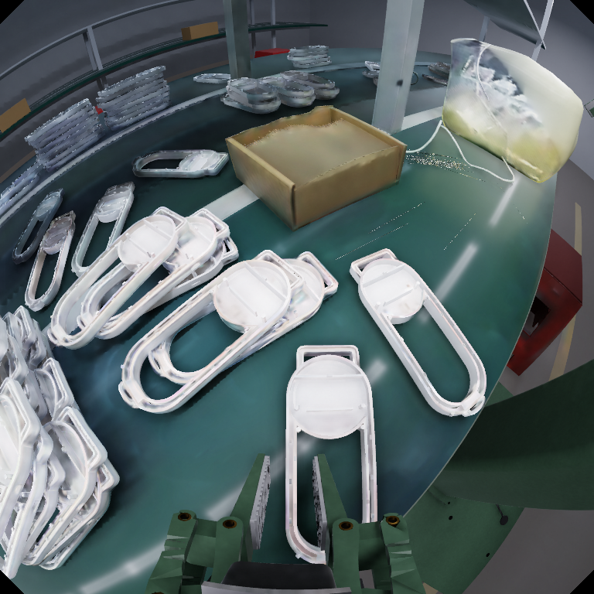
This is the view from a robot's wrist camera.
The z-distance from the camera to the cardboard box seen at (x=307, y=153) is 11 inches.
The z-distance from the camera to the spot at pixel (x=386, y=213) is 12 inches.
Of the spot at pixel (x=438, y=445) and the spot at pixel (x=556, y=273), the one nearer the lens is the spot at pixel (x=438, y=445).
